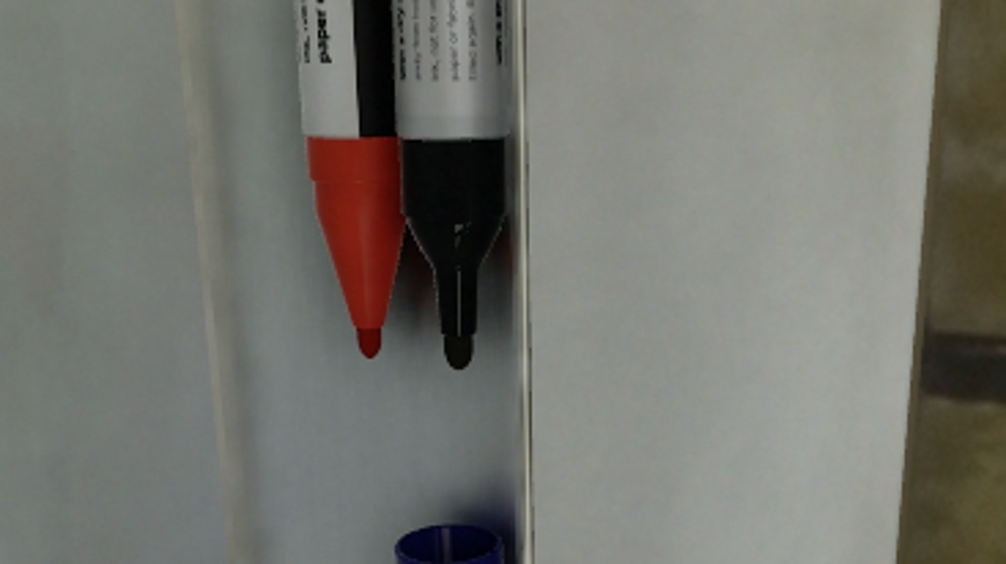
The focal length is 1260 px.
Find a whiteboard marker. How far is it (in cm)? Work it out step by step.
Location: (448, 198)
Endpoints: (400, 185), (506, 182)
Size in the image = √((506 - 400)² + (185 - 182)²) = 106 px
Physical size ≈ 1.4 cm
Distance from the camera = focal length · physical size / size in the image = 1260 · 1.4 / 106 = 16.6 cm
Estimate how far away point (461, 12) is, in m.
0.160
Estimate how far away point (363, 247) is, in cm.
17.6
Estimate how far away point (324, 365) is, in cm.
20.0
